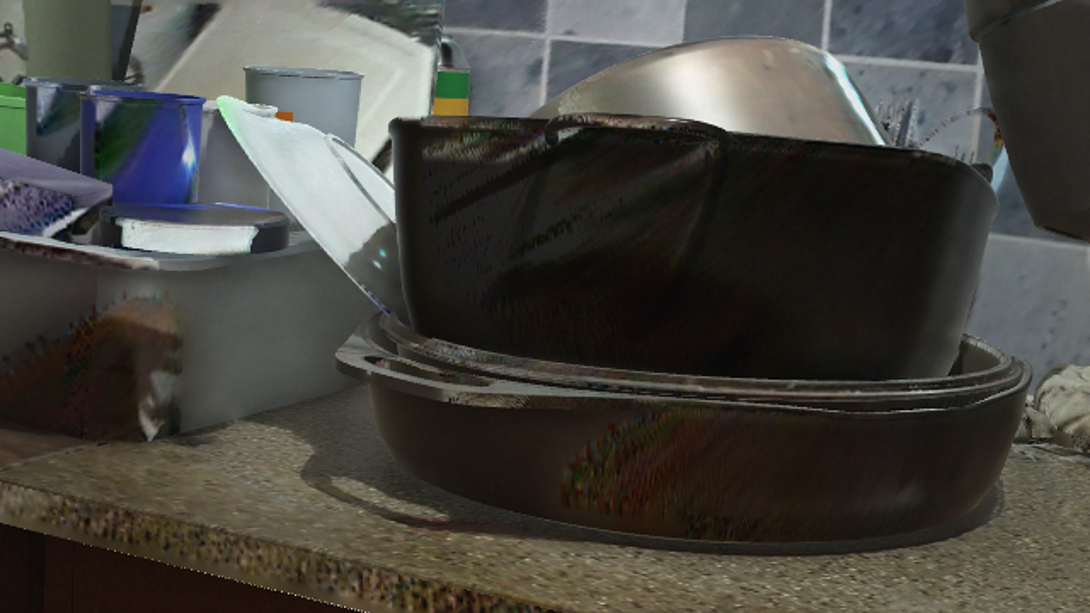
<question>Does the blue beaker near [159, 169] measure less than 2.6 cm from side to side? (yes/no)</question>
<answer>no</answer>
<question>camera to the blue beaker near [159, 169] distance pls
[centimetres] Reply in plain English.</question>
<answer>It's about 95.8 cm away.</answer>
<question>How far is the wide dark pan near [743, 460] located from the blue beaker near [159, 169] in centimetres? Reply in plain English.</question>
<answer>roughly 36.1 cm</answer>
